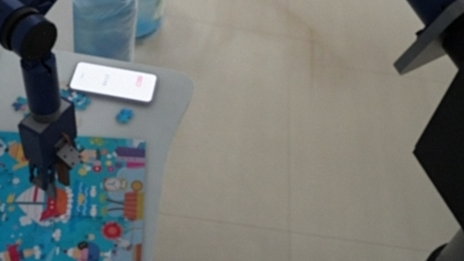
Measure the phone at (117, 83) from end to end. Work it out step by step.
True size ≈ 17.0 cm
Opposite edges: (72, 76), (154, 90)
Size in the image = √((154 − 72)² + (90 − 76)²) = 83 px
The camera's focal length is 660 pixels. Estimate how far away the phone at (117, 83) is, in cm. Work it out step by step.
Depth = focal length × true size ÷ size in the image = 660 × 17.0 ÷ 83 = 135.2 cm
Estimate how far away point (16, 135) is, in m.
1.235
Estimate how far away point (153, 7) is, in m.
2.485
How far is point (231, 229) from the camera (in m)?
2.062
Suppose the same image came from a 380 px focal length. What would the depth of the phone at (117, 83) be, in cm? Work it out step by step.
Depth = focal length × true size ÷ size in the image = 380 × 17.0 ÷ 83 = 77.8 cm
